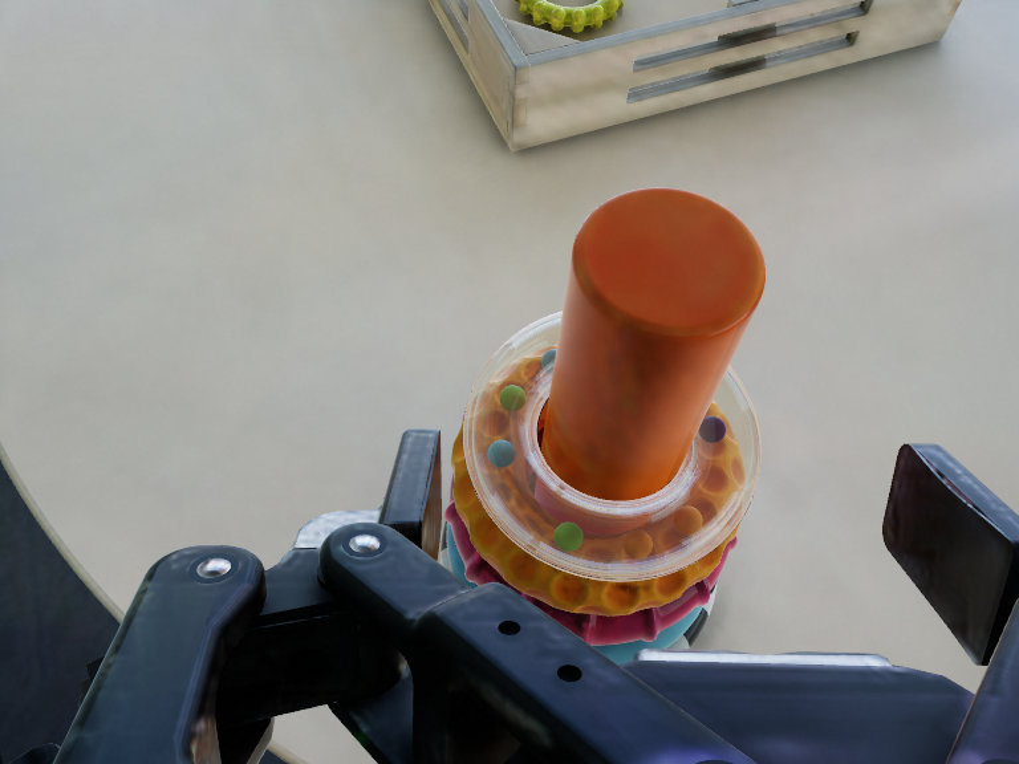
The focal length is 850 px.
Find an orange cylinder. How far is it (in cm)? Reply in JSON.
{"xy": [633, 364], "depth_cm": 17.2}
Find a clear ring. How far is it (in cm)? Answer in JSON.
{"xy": [510, 411], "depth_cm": 23.1}
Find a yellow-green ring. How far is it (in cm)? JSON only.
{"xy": [557, 12], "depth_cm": 48.8}
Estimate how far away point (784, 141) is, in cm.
46.5
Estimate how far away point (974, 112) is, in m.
0.482
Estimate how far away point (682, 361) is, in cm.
16.9
